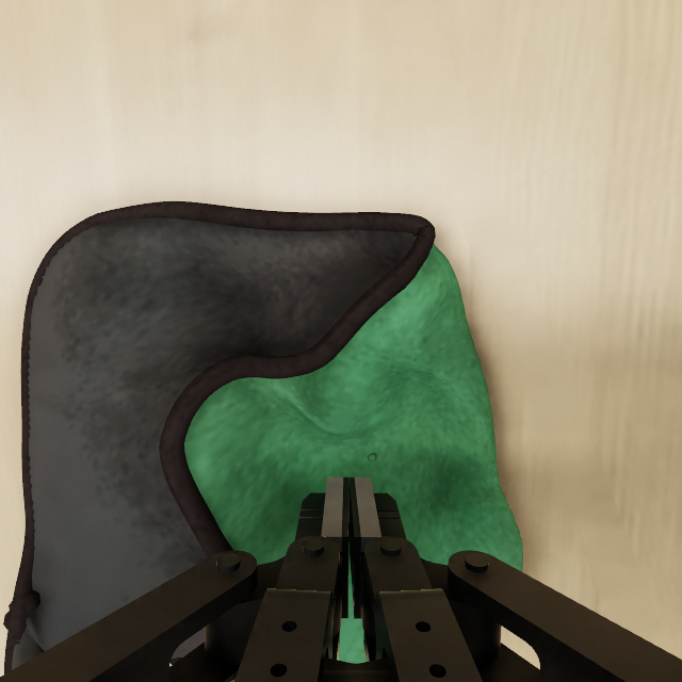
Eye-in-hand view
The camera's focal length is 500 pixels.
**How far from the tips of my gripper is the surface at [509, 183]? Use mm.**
130

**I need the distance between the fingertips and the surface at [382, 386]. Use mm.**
46

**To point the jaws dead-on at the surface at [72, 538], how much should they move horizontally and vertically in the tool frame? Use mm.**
91 to the left / 13 down

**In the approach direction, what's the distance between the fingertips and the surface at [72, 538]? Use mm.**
10

